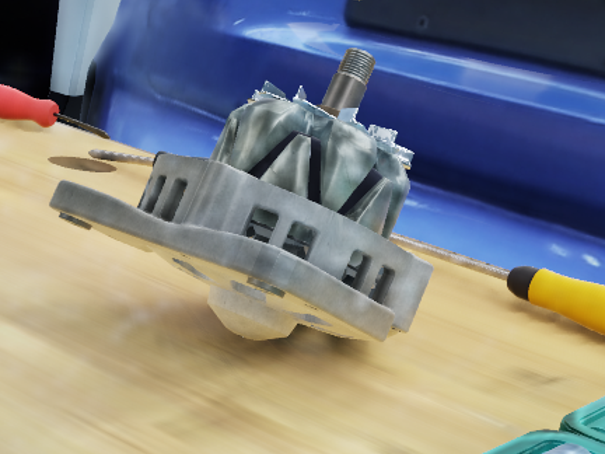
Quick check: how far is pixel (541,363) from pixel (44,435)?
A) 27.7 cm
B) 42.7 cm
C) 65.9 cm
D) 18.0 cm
A
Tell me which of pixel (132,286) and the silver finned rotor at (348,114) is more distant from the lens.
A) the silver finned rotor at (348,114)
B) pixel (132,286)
B
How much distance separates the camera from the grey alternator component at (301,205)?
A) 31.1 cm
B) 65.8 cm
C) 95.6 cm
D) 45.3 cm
D
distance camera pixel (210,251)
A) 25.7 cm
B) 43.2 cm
B
